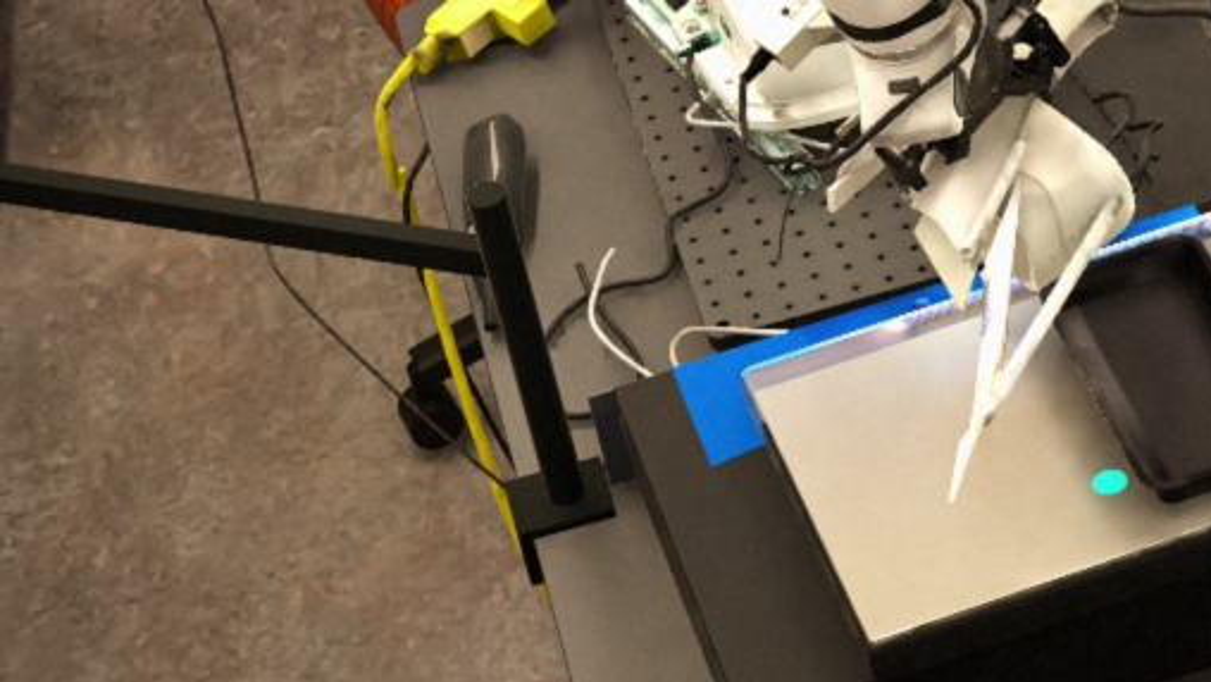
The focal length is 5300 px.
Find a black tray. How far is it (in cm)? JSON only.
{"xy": [1200, 408], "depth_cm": 355.7}
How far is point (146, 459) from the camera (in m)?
5.04
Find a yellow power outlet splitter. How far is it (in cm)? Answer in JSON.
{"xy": [480, 20], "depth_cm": 415.4}
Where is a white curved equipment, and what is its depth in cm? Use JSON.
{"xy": [1057, 215], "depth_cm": 346.8}
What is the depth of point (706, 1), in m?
4.02
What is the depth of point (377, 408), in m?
5.04
